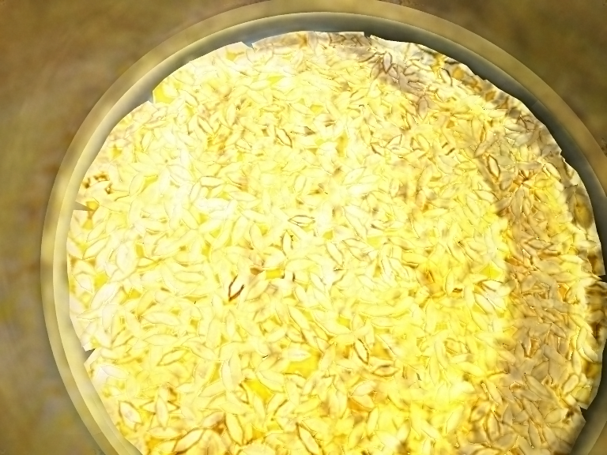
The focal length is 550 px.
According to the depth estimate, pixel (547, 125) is 17 cm from the camera.
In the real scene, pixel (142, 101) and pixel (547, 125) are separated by 12 cm, point to point.
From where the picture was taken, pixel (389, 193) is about 16 cm away.
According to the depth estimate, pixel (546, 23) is 16 cm from the camera.
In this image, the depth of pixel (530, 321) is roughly 15 cm.
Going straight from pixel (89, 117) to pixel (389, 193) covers 8 cm.
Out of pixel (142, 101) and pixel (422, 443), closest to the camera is pixel (422, 443).
